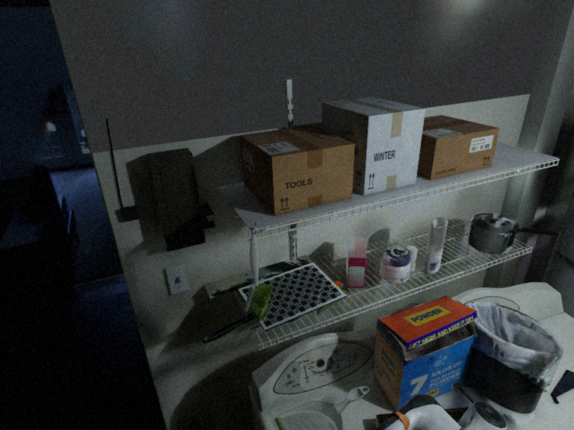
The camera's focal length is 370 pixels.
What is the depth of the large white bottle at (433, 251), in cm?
139.6
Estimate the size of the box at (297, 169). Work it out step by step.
Real size ~ 34.9 cm
Edge pixels: (243, 177), (353, 162)
Size in pixels = sqrt((353 - 243)**2 + (177 - 162)**2) = 111 px
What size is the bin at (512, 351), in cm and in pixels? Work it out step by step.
Real size ~ 30.8 cm
Edge pixels: (486, 397), (522, 312)
Size in pixels = sqrt((522 - 486)**2 + (397 - 312)**2) = 92 px
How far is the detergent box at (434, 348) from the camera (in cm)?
123.4
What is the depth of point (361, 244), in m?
1.36
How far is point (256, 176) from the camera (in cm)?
108.5
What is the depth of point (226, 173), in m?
1.22
